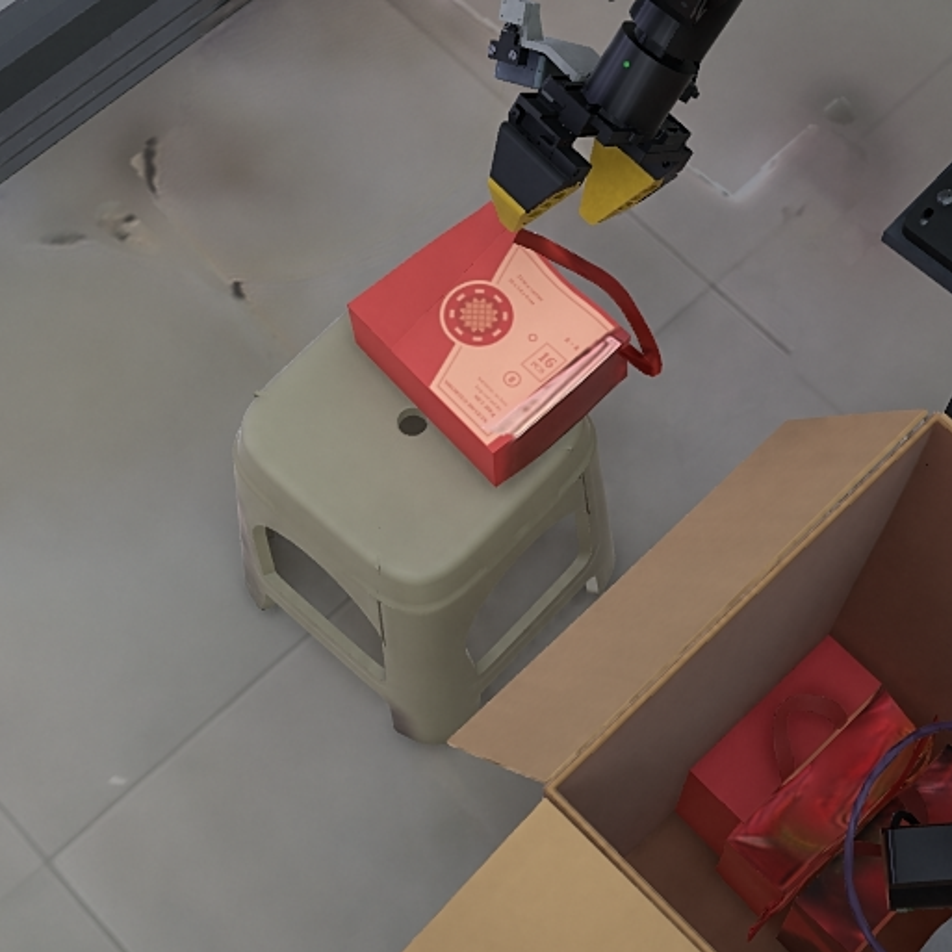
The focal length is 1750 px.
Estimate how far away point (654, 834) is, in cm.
147.1
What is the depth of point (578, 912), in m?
0.948
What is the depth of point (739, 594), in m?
1.007
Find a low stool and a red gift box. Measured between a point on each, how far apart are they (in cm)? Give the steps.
Low stool: pixel (295, 435), depth ≈ 129.1 cm
Red gift box: pixel (535, 333), depth ≈ 125.9 cm
Offset in the image plane ≈ 19.0 cm
Depth offset = 129.1 − 125.9 = 3.2 cm
Total distance = √(offset in the image plane² + depth offset²) = √(19.0² + 3.2²) = 19.3 cm
